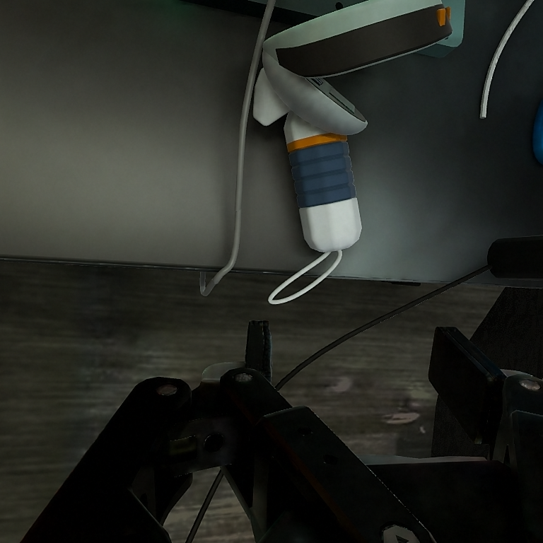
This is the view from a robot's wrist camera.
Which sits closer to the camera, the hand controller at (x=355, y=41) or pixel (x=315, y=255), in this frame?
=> hand controller at (x=355, y=41)
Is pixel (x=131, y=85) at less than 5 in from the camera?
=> No.
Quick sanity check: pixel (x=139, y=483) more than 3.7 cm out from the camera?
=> Yes.
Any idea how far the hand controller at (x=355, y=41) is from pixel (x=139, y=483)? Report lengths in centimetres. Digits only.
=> 19
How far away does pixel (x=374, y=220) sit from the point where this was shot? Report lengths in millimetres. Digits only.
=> 301
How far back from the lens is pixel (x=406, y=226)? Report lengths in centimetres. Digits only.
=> 31
